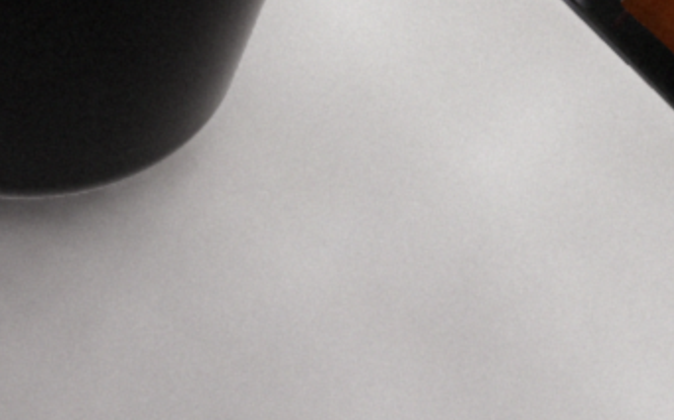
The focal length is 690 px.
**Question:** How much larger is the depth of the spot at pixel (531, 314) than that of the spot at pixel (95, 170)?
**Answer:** 5.2 cm

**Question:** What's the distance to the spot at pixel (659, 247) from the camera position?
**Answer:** 23.3 cm

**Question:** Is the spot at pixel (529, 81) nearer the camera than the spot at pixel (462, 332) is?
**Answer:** no

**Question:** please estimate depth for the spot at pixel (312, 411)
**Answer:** 16.7 cm

